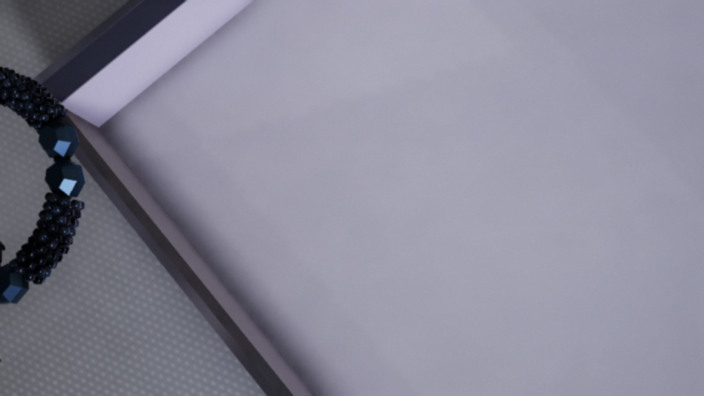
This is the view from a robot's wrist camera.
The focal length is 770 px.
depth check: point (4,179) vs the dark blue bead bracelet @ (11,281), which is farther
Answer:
Point (4,179)
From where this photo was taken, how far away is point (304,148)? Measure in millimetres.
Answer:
Approximately 215 mm
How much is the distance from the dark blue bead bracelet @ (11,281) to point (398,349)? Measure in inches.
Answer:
Approximately 4.0 in
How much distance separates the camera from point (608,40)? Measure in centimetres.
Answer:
Approximately 21.5 cm
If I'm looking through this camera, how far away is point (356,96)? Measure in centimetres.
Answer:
Approximately 21.7 cm
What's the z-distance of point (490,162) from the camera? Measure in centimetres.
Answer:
Approximately 21.3 cm
